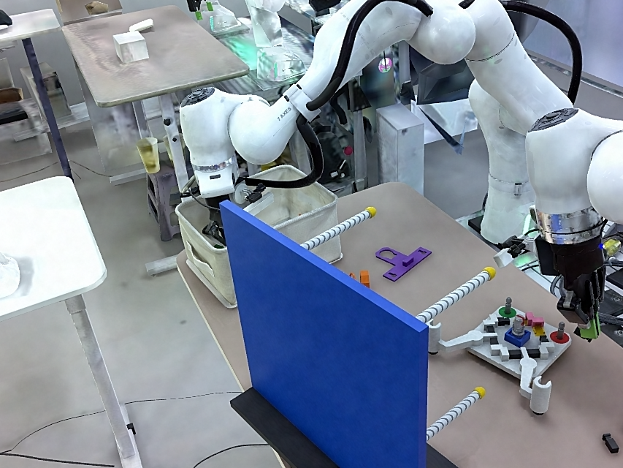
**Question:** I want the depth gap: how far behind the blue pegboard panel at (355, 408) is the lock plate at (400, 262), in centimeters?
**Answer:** 54 cm

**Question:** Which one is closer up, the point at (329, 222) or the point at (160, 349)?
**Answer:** the point at (329, 222)

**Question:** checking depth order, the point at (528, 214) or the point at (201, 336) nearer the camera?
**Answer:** the point at (528, 214)

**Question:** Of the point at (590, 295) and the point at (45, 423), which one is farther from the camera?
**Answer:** the point at (45, 423)

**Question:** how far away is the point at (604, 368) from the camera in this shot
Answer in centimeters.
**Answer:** 111 cm

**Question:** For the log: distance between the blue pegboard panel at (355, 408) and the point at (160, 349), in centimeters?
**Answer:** 182 cm

